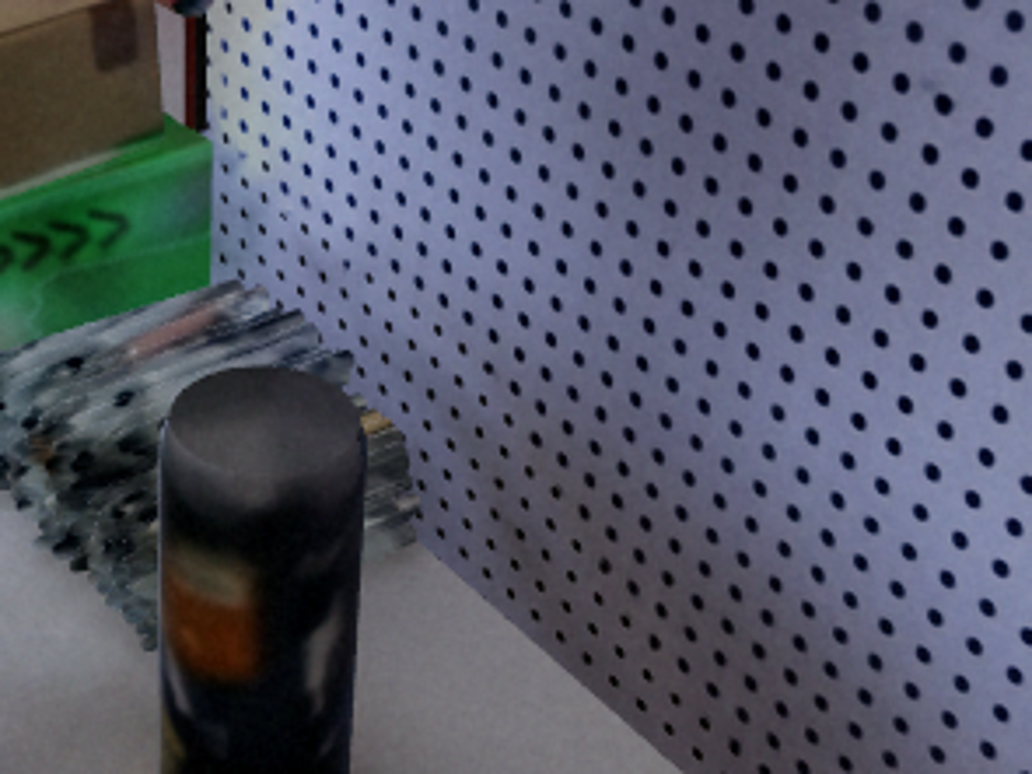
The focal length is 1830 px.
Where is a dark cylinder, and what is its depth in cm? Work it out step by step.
Position in the image: (278, 593)
Edge pixels: (157, 618), (356, 618)
Size in pixels = 356 − 157 = 199 px
Real size ≈ 6.6 cm
Depth = focal length × real size ÷ size in pixels = 1830 × 6.6 ÷ 199 = 60.7 cm
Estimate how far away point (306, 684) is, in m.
0.606
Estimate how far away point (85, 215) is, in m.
0.818
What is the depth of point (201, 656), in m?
0.597
